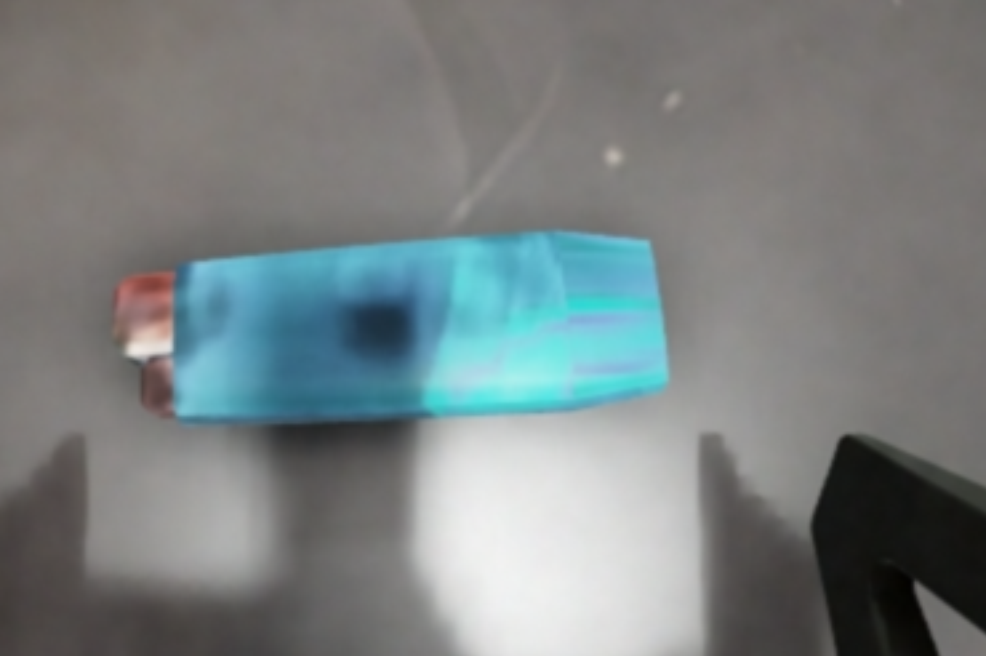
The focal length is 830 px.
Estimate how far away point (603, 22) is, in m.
0.14
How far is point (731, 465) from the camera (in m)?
0.13
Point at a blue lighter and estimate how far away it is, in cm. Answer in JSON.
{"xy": [345, 316], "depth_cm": 12.0}
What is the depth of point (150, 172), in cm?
13.8
